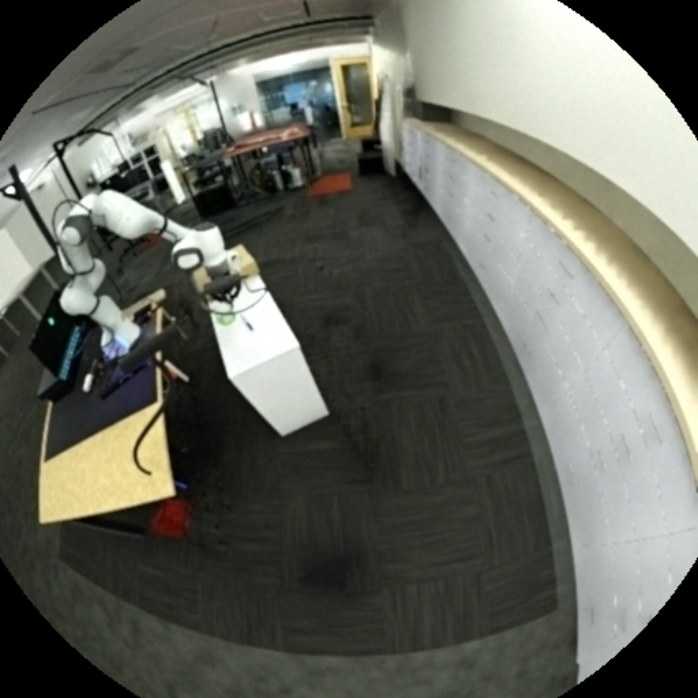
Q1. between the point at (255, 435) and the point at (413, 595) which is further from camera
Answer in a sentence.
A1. It would be the point at (255, 435).

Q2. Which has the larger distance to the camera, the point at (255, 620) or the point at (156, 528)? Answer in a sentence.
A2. The point at (156, 528) is further away.

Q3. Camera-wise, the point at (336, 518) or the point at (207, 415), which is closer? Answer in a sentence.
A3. The point at (336, 518) is closer to the camera.

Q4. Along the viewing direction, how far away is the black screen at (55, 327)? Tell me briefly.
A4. Somewhere near 36.4 inches.

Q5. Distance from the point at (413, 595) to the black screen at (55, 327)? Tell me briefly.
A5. 90.5 inches or so.

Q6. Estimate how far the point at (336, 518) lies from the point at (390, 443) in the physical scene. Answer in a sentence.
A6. I'd say 19.2 inches.

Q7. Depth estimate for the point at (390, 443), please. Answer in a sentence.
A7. I'd estimate 55.9 inches.

